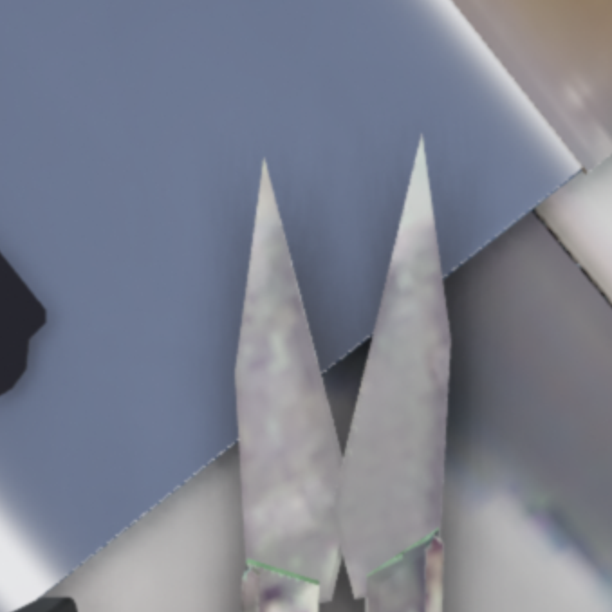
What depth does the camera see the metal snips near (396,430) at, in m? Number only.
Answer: 0.096
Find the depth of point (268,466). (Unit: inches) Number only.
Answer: 3.8
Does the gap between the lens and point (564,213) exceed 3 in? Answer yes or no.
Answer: yes
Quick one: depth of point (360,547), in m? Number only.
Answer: 0.096
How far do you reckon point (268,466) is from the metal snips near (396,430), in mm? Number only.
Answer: 13
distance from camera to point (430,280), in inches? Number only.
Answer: 3.8
